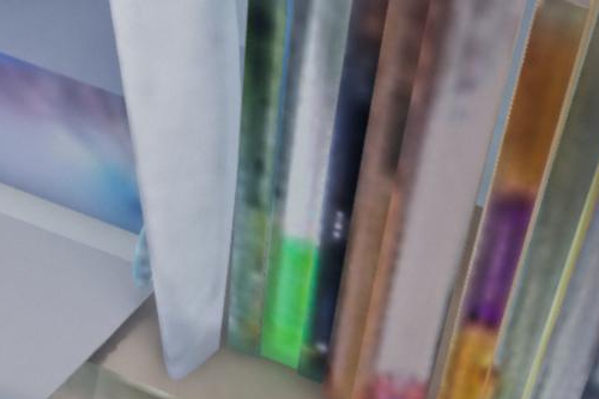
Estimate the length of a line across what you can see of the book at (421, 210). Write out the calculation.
Actual size ~ 3.4 cm
Opposite edges: (390, 203), (470, 223)
Size in the image = sqrt((470 - 390)**2 + (223 - 203)**2) = 82 px
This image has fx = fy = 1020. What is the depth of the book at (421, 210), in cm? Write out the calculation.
Distance = focal length * actual size / size in the image = 1020 * 3.4 / 82 = 42.3 cm
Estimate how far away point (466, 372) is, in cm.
45.6
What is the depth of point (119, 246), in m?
0.545
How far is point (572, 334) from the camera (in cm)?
44.5
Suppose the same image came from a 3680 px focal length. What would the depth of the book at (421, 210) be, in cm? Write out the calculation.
Distance = focal length * actual size / size in the image = 3680 * 3.4 / 82 = 152.6 cm
